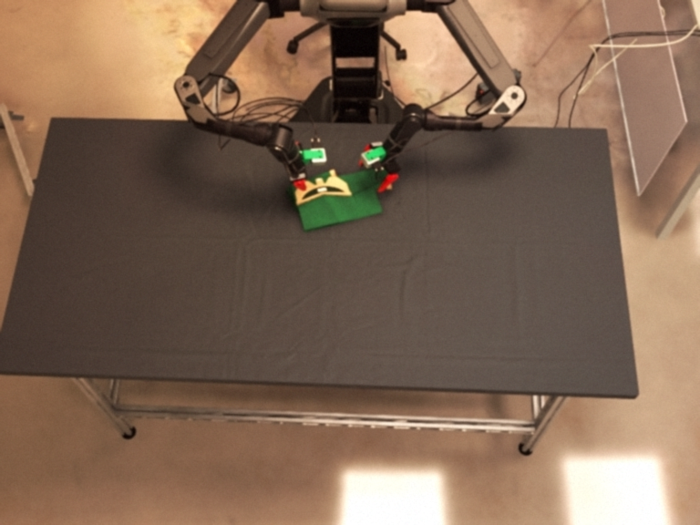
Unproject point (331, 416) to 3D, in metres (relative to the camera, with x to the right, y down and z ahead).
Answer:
(-0.065, 0.532, 2.703)

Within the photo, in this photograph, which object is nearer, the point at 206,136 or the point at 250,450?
the point at 206,136

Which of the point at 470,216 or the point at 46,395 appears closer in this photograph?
the point at 470,216

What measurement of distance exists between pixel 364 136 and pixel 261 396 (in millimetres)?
1136

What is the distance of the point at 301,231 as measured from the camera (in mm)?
2308

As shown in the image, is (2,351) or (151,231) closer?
(2,351)

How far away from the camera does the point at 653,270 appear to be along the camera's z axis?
3.28 m

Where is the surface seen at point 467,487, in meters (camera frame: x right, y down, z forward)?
(0.427, 0.819, 2.845)

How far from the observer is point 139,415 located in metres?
2.71

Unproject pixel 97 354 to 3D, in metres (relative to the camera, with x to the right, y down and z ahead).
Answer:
(-0.687, 0.249, 2.120)

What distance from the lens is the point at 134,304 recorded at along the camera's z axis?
7.194 ft

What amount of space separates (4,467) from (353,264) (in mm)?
1629

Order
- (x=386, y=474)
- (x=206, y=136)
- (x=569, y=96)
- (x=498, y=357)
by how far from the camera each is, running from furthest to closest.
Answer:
(x=569, y=96)
(x=386, y=474)
(x=206, y=136)
(x=498, y=357)

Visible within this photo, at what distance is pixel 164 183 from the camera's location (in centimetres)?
239.6

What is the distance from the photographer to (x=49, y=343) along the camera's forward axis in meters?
2.14

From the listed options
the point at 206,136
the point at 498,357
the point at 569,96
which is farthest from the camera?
the point at 569,96

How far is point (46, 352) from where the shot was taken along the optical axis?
212.4 centimetres

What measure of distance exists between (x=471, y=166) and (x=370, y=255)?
44.9cm

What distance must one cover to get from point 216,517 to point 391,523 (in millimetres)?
627

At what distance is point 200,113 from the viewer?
80.13 inches

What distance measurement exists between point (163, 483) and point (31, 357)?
944mm

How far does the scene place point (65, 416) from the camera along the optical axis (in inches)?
117.72

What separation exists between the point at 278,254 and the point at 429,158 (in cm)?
57.3
